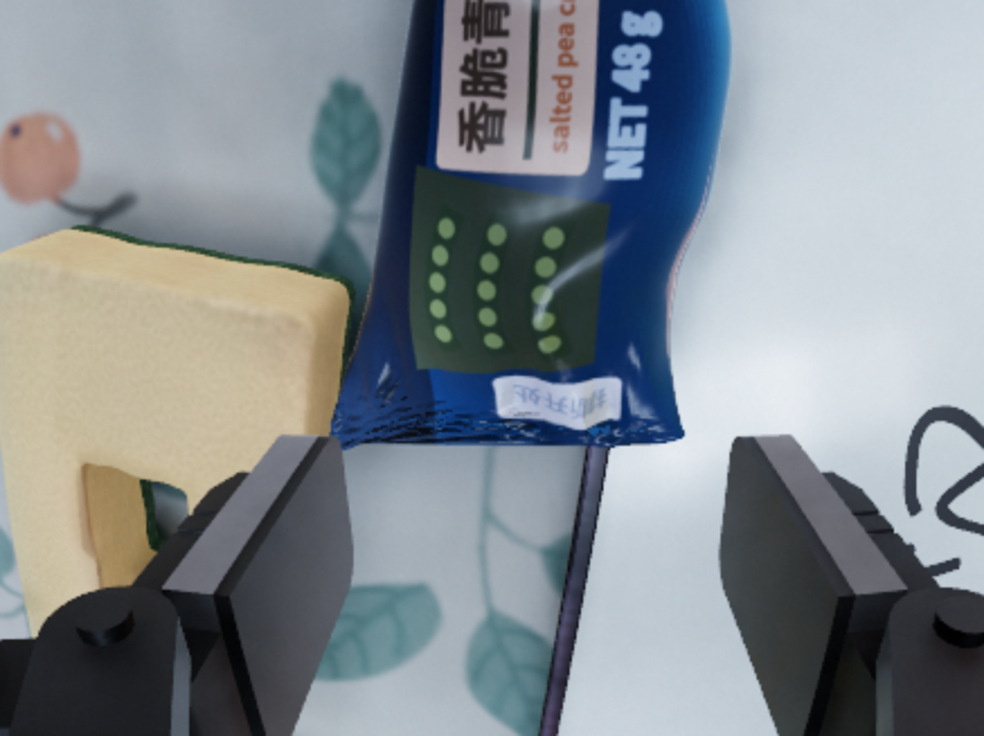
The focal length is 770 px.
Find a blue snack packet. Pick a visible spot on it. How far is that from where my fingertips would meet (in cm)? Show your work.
Where the fingertips would meet: at (535, 520), depth ≈ 9.3 cm
Blue snack packet: at (570, 124), depth ≈ 11.4 cm
Ahead = object depth − fingertip depth = 11.4 − 9.3 = 2.1 cm
Right of the fingertips ≈ 0.5 cm
Down from the fingertips ≈ -5.5 cm
Total distance = √(ahead² + right² + down²) = √(2.1² + 0.5² + (-5.5)²) = 5.9 cm
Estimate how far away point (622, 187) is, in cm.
11.5
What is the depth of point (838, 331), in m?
0.152
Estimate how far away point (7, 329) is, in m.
0.124
